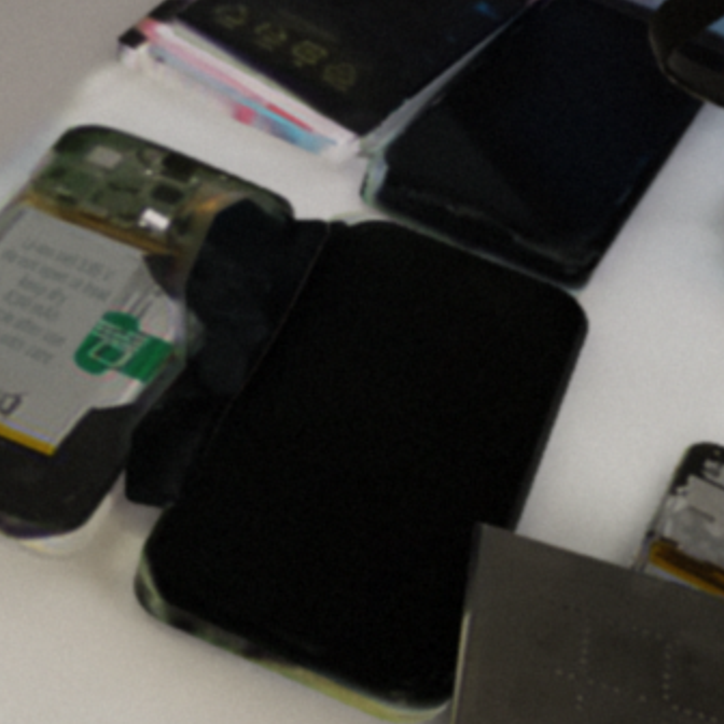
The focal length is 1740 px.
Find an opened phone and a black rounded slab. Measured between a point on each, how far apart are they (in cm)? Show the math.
Opened phone: pixel (46, 281), depth ≈ 48.4 cm
Black rounded slab: pixel (410, 449), depth ≈ 45.3 cm
Offset across the image ≈ 10.8 cm
Depth offset = 48.4 - 45.3 = 3.1 cm
Straight-line distance = √(offset across the image² + depth offset²) = √(10.8² + 3.1²) = 11.2 cm
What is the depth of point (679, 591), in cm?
43.2
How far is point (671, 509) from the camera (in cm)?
45.5
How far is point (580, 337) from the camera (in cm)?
49.3
